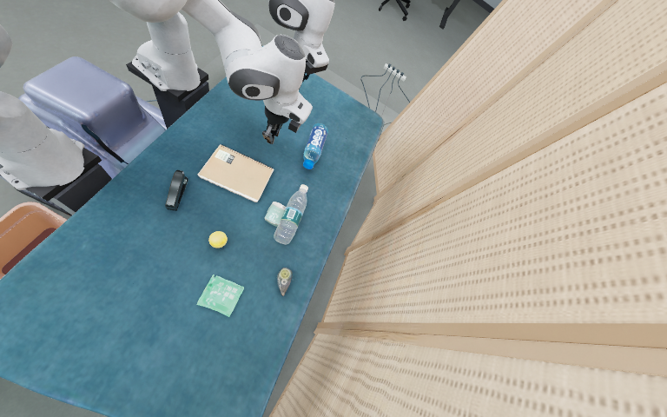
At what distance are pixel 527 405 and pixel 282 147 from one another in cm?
97.9

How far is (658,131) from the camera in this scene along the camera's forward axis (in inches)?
15.98

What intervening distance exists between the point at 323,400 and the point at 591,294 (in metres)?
0.836

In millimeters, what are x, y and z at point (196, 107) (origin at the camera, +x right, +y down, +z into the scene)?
(-522, -386, 954)

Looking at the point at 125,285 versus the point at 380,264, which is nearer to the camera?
the point at 125,285

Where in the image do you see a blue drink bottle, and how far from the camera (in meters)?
[314, 147], 0.990 meters

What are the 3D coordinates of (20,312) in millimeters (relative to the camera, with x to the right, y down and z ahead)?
(-734, 243, 586)

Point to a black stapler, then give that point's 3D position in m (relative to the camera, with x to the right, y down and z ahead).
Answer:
(172, 201), at (-0.489, -0.020, 0.759)

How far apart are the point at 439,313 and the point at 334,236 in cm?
43.5

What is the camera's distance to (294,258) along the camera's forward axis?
0.861m

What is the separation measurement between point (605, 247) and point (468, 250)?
0.280 metres

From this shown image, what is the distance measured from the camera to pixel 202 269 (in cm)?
75.1

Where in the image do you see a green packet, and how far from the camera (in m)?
(228, 296), 0.741 m

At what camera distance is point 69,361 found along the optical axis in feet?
1.911

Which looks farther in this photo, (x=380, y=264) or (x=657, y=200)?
(x=380, y=264)

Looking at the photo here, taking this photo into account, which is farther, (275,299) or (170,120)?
(170,120)

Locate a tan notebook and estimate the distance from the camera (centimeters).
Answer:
(247, 182), 89.7 centimeters

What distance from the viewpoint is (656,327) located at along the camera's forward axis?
0.302m

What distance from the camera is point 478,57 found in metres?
1.189

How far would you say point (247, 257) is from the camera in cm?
80.8

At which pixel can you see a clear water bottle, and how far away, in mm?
(287, 223), 832 mm

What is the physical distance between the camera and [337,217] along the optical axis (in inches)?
38.64
